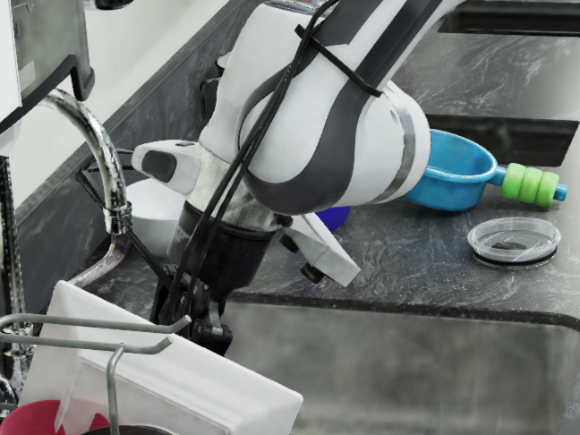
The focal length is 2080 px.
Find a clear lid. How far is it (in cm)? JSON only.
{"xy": [536, 247], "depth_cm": 199.1}
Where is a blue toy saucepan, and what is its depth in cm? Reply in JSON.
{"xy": [444, 176], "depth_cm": 208.8}
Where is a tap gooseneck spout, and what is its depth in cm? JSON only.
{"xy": [114, 203], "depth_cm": 162.4}
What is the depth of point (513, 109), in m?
2.40
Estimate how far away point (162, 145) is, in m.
1.69
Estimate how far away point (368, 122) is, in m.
1.54
